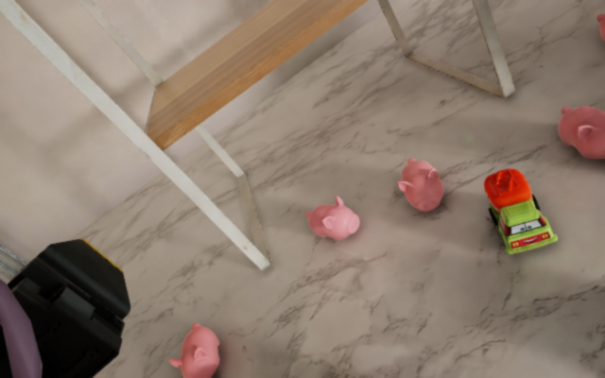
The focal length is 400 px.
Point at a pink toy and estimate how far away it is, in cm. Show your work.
Location: (332, 217)
Endpoints: (313, 231), (351, 210)
Size in pixels = √((351 - 313)² + (231 - 210)²) = 43 px
True size ≈ 4.1 cm
Depth = focal length · true size / size in pixels = 400 · 4.1 / 43 = 38.1 cm
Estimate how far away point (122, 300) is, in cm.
24.4
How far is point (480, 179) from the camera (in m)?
0.326
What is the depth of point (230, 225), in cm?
35.7
